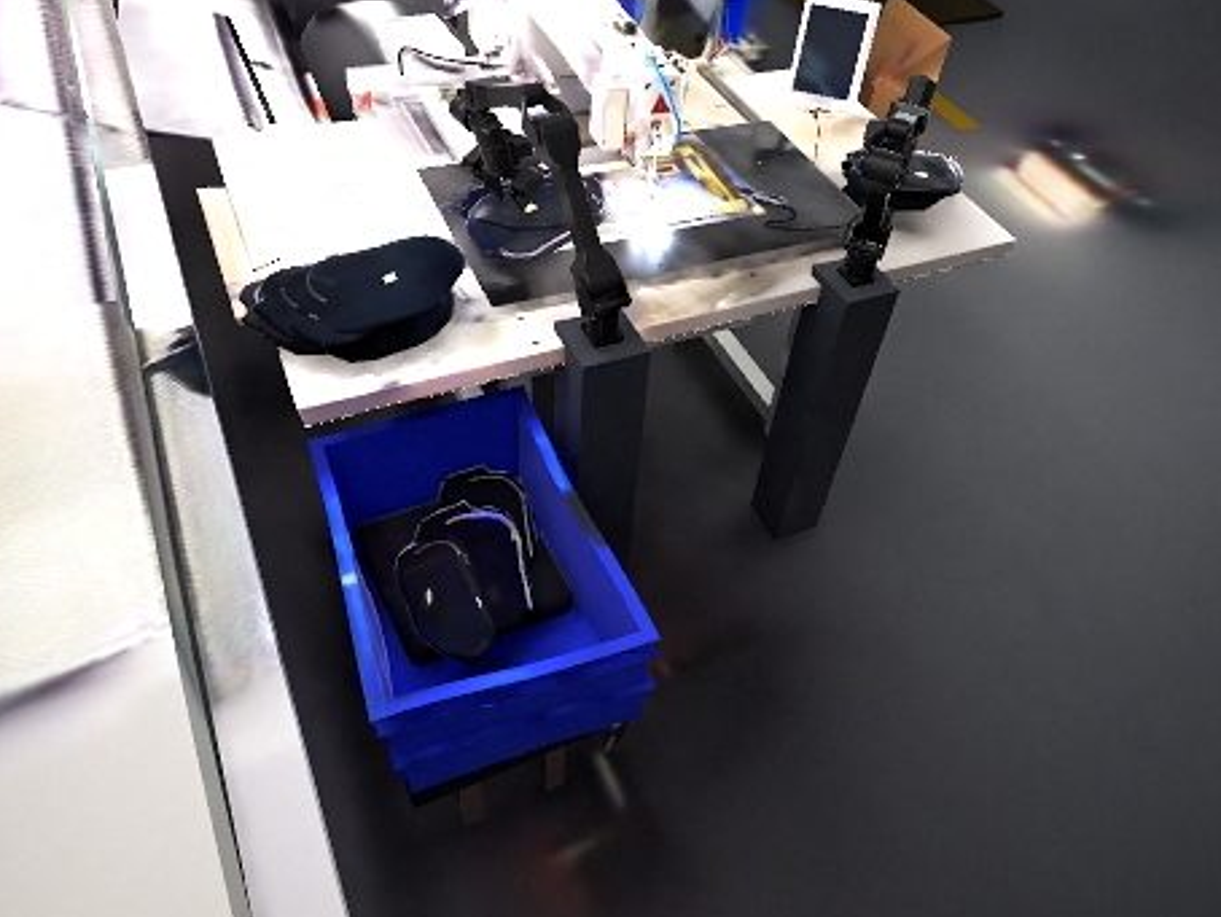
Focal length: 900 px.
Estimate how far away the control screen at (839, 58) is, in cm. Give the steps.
True size ~ 18.1 cm
Endpoints: (796, 48), (865, 64)
Size in pixels = sqrt((865 - 796)**2 + (64 - 48)**2) = 71 px
Depth = focal length * true size / size in pixels = 900 * 18.1 / 71 = 229.4 cm
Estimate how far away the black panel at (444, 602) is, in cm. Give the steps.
True size ~ 14.1 cm
Endpoints: (409, 615), (481, 589)
Size in pixels = sqrt((481 - 409)**2 + (615 - 589)**2) = 77 px
Depth = focal length * true size / size in pixels = 900 * 14.1 / 77 = 164.8 cm
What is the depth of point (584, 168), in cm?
210.6
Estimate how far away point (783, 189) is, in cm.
216.4
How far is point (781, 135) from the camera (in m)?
2.34
